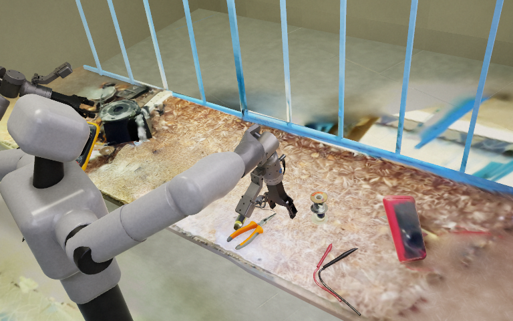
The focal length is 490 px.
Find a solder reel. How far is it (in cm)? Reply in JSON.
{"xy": [316, 197], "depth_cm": 147.1}
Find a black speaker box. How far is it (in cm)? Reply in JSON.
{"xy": [125, 119], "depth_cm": 187.2}
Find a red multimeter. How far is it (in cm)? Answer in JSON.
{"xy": [412, 237], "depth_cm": 135.3}
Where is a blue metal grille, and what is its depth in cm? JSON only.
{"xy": [258, 119], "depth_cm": 194.4}
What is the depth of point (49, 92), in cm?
159.1
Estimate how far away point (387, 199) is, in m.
1.395
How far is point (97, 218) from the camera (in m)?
1.187
